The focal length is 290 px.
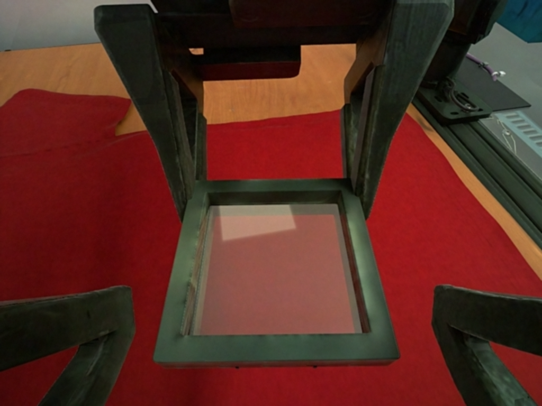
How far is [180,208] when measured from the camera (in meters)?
0.117

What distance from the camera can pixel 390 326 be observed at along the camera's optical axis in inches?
3.32

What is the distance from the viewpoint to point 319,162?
1.103 ft

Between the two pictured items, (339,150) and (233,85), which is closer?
(339,150)

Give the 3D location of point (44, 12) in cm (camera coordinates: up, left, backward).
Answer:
(35.5, 42.3, -54.3)

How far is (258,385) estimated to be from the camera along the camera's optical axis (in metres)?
0.199

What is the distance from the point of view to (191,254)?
10.0 cm

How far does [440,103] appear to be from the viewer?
39.1 cm

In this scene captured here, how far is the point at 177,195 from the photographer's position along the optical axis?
0.376 ft

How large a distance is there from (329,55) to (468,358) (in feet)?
1.737

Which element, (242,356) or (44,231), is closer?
(242,356)

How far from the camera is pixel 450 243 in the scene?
0.879 feet

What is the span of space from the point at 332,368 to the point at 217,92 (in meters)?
0.387

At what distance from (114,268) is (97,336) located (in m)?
0.211

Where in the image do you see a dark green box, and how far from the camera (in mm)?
[289, 239], 114 mm

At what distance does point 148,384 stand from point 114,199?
7.25 inches

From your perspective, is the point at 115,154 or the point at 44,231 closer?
the point at 44,231

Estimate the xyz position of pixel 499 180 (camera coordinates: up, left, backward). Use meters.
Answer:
(0.025, -0.251, -0.319)
